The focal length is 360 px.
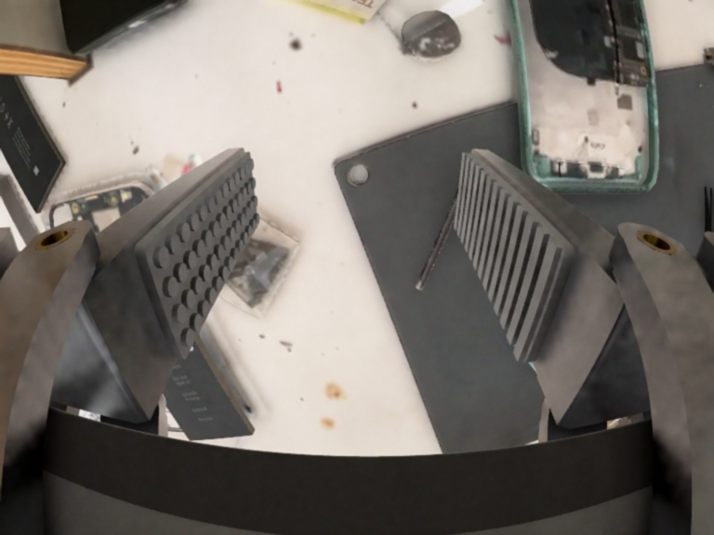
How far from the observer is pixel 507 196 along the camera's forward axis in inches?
2.40

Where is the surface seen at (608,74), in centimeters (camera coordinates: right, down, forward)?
(11.2, -8.6, 11.7)

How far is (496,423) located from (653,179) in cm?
15.3

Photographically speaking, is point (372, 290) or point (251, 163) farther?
point (372, 290)

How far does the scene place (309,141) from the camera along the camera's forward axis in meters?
0.14

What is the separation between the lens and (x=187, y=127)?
0.469 feet

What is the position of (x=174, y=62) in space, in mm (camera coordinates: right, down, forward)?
(-84, -95, 133)

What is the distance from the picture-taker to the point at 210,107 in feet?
0.46

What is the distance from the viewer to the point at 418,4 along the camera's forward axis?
0.12m

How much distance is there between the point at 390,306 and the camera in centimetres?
16.1

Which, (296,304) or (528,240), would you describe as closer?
(528,240)

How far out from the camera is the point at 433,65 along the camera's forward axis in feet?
0.42

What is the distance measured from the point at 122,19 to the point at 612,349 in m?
0.20

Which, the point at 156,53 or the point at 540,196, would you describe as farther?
the point at 156,53

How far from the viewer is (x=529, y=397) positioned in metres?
0.17

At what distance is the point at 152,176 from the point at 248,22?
0.08 meters

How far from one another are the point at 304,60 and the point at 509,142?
0.09 meters
